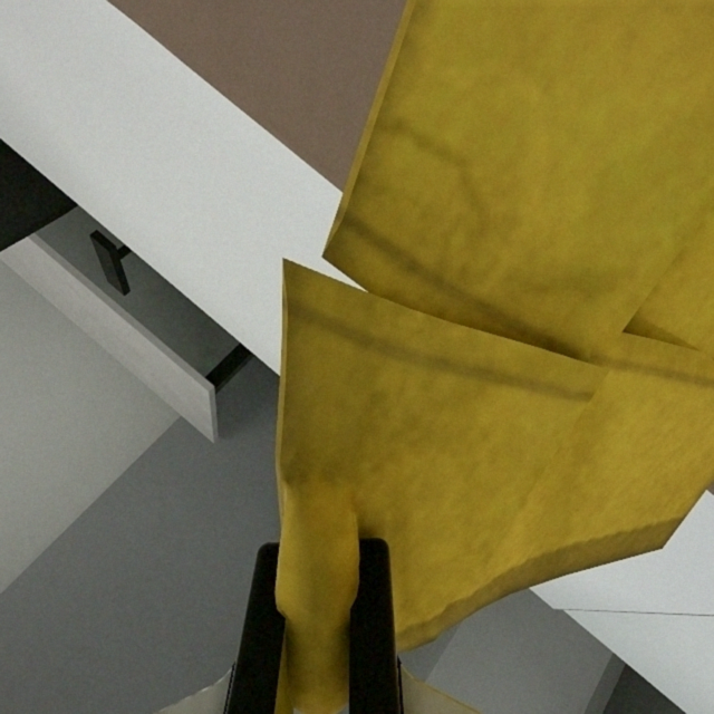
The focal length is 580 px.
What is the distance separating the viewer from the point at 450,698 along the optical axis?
0.07m

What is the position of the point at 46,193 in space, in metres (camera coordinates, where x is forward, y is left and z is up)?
(1.447, 0.771, 0.406)

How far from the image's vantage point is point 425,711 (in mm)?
74

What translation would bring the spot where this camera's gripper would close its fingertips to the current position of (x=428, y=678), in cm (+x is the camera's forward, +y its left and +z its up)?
(160.9, -21.7, -90.6)

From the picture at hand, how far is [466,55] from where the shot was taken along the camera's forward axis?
0.296ft

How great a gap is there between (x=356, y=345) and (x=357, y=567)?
3.3 cm

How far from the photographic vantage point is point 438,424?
0.10 m

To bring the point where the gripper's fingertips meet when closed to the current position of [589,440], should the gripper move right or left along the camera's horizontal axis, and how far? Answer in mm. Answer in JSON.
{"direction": "right", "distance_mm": 52}

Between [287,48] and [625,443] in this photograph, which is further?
[287,48]

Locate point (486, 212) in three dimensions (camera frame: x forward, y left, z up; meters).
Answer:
(0.095, -0.021, 0.024)

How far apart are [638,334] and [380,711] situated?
8.2 cm

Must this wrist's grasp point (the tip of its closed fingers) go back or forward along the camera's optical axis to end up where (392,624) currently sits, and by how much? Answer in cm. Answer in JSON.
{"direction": "back", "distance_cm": 2.0}

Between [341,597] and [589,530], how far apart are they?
0.08 meters

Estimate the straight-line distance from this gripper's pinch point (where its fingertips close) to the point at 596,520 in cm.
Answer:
7.3

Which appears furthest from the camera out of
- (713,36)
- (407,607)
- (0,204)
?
(0,204)

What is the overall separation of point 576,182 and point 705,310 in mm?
44

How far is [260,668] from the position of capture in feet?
0.25

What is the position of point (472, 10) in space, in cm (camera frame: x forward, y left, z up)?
(8.9, -1.8, 5.3)

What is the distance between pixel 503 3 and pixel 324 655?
0.10m

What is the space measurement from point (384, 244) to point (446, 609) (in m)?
0.08

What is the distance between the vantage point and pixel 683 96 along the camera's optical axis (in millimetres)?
94

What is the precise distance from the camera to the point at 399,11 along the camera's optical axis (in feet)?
1.41

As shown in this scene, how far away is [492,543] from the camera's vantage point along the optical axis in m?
0.12

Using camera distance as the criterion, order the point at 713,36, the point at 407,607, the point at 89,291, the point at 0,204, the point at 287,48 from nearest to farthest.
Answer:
the point at 713,36
the point at 407,607
the point at 287,48
the point at 0,204
the point at 89,291

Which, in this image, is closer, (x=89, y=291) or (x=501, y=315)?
(x=501, y=315)

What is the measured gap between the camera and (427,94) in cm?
9.1

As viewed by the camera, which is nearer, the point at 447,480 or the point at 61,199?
the point at 447,480
